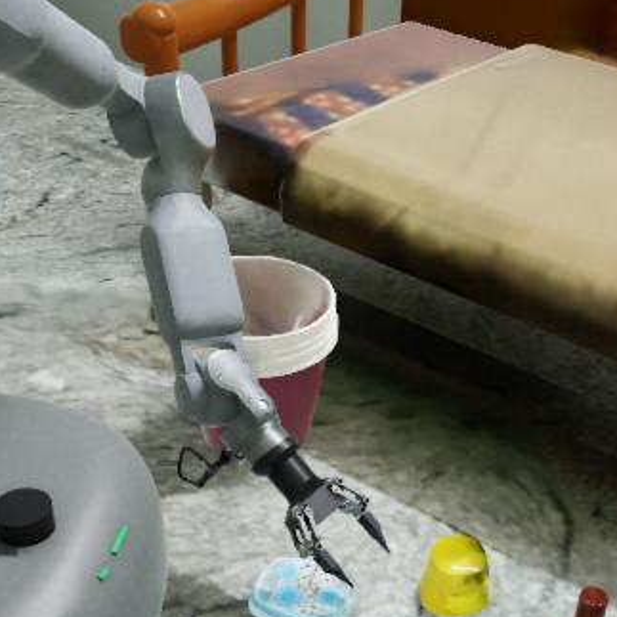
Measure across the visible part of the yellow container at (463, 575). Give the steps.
Actual span ~ 9.2 cm
Edge pixels: (422, 575), (488, 575)
Apparent span = 488 - 422 = 66 px
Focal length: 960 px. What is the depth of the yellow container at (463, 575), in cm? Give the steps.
Depth = focal length * actual span / apparent span = 960 * 9.2 / 66 = 133.8 cm
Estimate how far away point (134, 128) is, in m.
1.202
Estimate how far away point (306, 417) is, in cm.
154.9
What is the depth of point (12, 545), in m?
1.000
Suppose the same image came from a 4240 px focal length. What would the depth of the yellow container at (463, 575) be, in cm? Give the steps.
Depth = focal length * actual span / apparent span = 4240 * 9.2 / 66 = 591.0 cm
